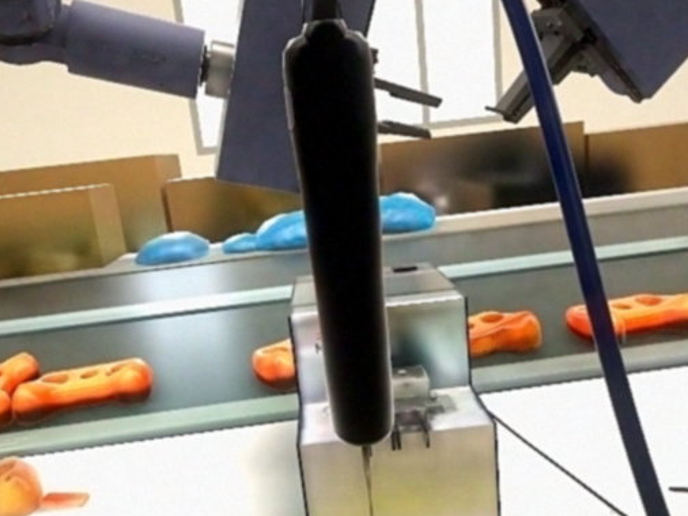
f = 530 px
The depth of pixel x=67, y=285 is 4.2 ft.
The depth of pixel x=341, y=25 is 0.7 ft.
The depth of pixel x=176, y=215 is 6.4 ft.
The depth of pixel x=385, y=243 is 4.6 ft.
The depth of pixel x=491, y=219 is 5.1 ft.
